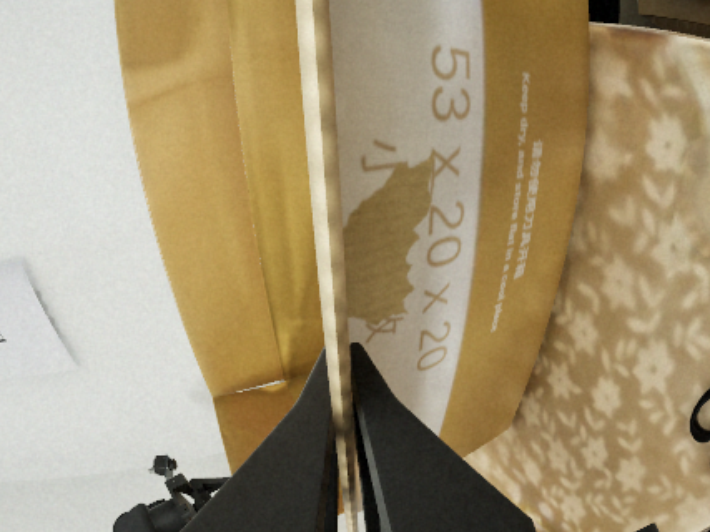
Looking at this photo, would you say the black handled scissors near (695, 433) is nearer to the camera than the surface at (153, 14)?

Yes.

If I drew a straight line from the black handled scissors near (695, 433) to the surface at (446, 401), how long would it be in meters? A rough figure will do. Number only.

0.19

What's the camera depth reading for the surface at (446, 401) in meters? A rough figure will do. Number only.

0.26

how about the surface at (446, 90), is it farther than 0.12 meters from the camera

Yes.

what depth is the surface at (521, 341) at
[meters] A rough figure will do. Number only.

0.28

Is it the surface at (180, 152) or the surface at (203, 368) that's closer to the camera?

surface at (180, 152)

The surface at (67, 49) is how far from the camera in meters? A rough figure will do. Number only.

0.25

